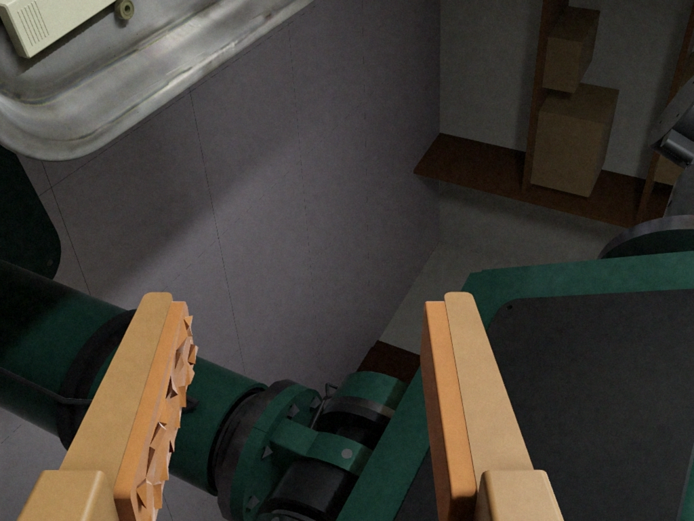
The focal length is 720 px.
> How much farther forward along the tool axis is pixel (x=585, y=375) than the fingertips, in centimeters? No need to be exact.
That'd be 21 centimeters.
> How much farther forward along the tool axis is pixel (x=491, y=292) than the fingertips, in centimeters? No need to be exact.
That'd be 33 centimeters.
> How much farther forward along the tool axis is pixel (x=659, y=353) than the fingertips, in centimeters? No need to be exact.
That'd be 21 centimeters.
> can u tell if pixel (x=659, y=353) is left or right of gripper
I'm going with right.
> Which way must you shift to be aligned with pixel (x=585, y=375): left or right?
Easy: right.
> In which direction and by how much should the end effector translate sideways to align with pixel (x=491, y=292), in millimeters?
About 113 millimeters to the right, I think.
